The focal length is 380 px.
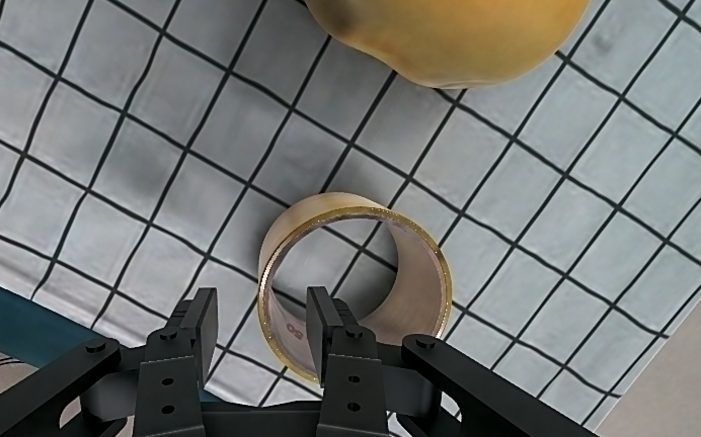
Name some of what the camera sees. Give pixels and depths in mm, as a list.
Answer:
- yellow tape roll [420,292]: 205 mm

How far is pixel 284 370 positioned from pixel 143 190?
14.0 centimetres

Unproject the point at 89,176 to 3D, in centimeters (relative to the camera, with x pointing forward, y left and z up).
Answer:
(18.4, 14.8, 2.5)

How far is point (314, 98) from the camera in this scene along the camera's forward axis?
20.8cm

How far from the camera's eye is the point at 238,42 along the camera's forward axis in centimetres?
19.3

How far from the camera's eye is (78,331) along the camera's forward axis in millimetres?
198

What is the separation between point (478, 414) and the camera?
3.51 inches

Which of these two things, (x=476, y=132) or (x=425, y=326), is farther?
(x=476, y=132)

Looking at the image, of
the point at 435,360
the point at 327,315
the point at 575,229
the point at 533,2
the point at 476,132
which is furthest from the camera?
the point at 575,229

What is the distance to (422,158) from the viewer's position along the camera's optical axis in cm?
22.9

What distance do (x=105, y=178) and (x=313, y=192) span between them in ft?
0.384

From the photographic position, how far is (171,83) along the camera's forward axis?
7.40 inches

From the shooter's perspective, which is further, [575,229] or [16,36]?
[575,229]

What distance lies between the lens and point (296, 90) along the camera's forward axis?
0.205 metres

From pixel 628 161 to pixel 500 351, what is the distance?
130 mm

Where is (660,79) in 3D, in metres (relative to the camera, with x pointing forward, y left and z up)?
(0.253, -0.156, 0.074)

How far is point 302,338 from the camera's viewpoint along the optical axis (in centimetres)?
20.4
